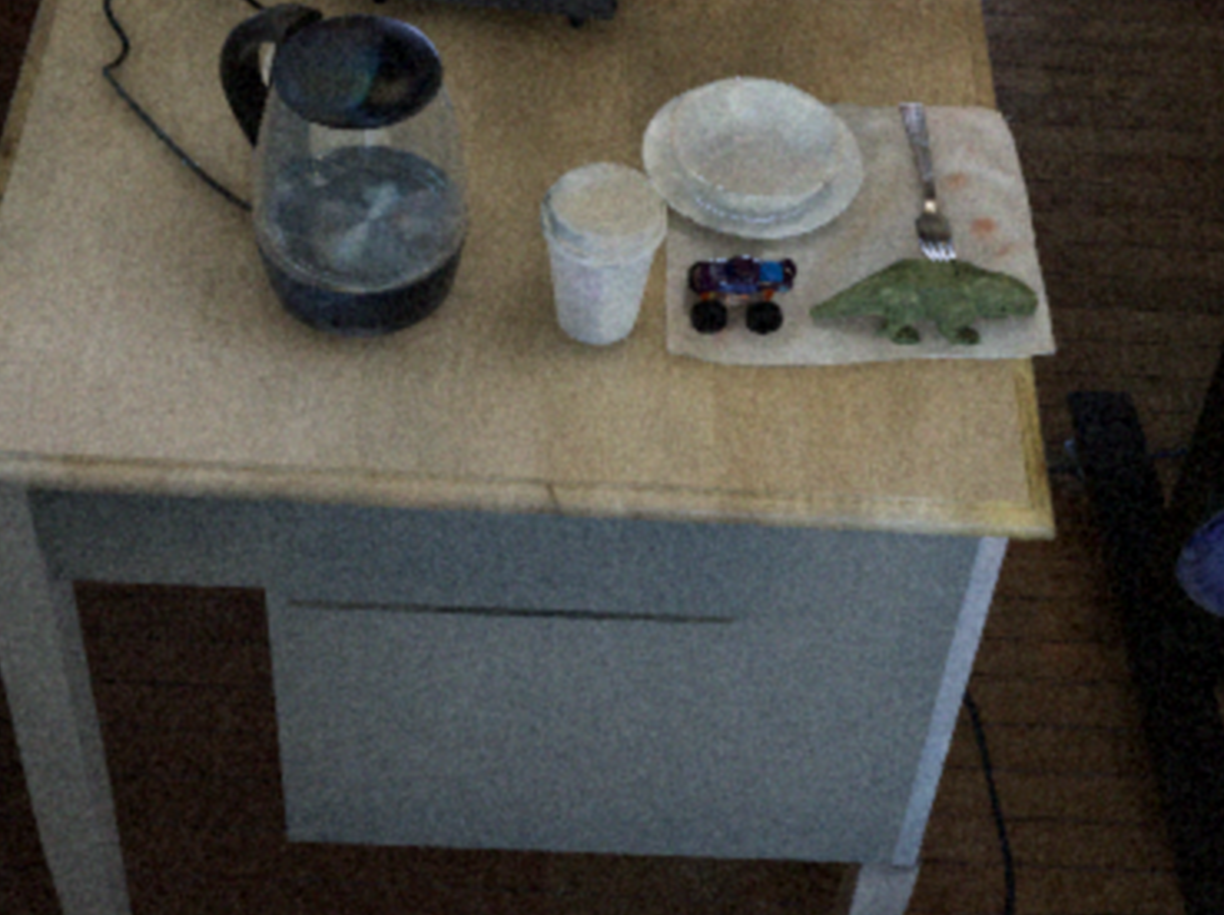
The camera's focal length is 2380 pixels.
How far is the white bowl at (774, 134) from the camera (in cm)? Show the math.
Actual size: about 13.5 cm
Opposite edges: (670, 144), (845, 144)
Size in pixels = 845 - 670 = 175 px
Distance = focal length * actual size / size in pixels = 2380 * 13.5 / 175 = 183.6 cm
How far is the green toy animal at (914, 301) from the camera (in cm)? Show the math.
Actual size: about 16.0 cm
Opposite edges: (819, 301), (1037, 301)
Size in pixels = 1037 - 819 = 218 px
Distance = focal length * actual size / size in pixels = 2380 * 16.0 / 218 = 174.7 cm
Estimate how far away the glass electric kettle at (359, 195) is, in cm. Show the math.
Actual size: about 23.2 cm
Opposite edges: (319, 10), (388, 324)
Size in pixels = sqrt((388 - 319)^2 + (324 - 10)^2) = 321 px
Distance = focal length * actual size / size in pixels = 2380 * 23.2 / 321 = 172.0 cm
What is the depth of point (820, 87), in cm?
195.4
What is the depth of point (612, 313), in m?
1.71
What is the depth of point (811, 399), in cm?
171.6
